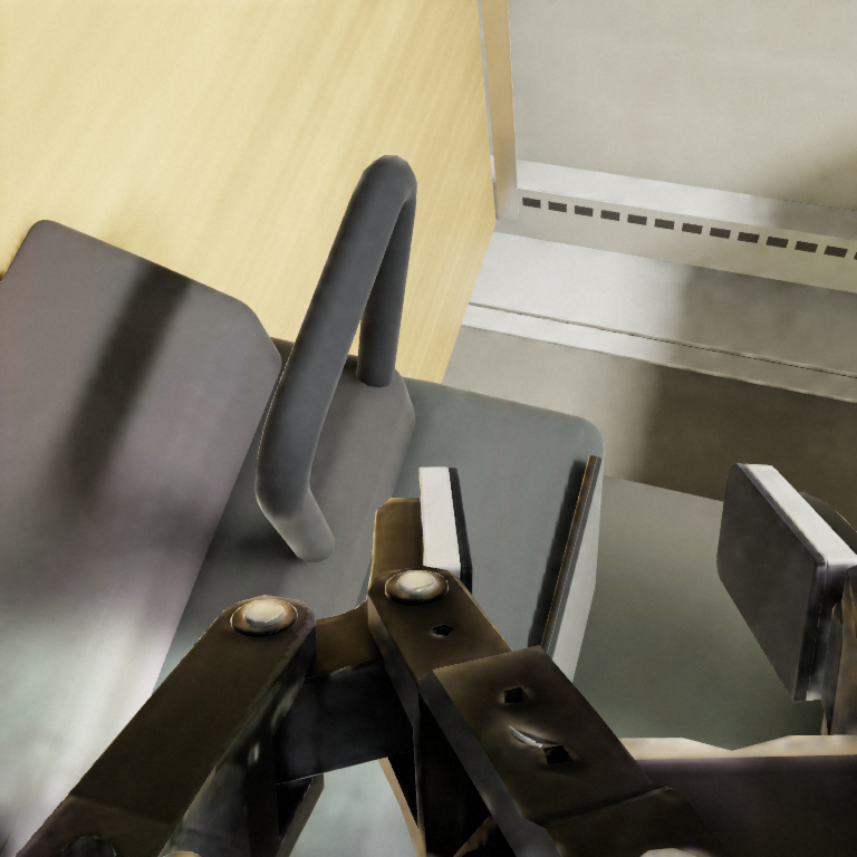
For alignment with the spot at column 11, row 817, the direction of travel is left.
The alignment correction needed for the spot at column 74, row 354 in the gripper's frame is 13.2 centimeters left and 1.3 centimeters down.
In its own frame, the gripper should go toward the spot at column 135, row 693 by 11.3 centimeters left and 10.9 centimeters down.
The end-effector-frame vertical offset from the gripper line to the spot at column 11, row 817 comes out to 11.6 centimeters down.
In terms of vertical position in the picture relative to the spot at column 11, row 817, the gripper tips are further up.
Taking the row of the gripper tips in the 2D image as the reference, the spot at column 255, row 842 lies below it.
